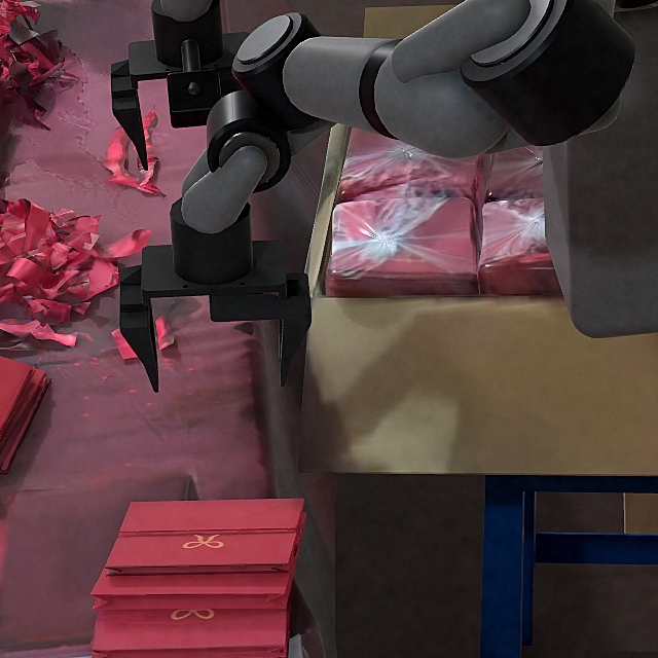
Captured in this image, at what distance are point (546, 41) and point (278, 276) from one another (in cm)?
40.4

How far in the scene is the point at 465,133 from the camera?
157.9 centimetres

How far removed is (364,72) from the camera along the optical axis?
1.65 m

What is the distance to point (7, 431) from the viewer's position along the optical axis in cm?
216.3

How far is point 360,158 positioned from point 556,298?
331mm

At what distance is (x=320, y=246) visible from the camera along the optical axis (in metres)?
2.66

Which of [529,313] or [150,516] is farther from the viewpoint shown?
[529,313]

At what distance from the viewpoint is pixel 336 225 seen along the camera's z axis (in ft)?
8.59

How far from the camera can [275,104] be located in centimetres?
177.8

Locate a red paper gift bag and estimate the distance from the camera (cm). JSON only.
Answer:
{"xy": [205, 551], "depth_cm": 197.1}

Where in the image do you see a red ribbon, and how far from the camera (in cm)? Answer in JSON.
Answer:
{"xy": [120, 176], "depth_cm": 256.8}

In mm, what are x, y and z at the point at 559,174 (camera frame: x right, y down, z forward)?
(178, -119, 2023)

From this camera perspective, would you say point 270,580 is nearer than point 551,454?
Yes

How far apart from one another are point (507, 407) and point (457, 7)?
0.94 m

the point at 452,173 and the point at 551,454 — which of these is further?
the point at 452,173

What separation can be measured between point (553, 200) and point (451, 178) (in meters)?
0.61

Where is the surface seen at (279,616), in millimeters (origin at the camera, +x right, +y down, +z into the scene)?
(-37, 211, 1926)

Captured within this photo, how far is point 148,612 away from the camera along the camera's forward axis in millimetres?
1941

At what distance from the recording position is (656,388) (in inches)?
96.11
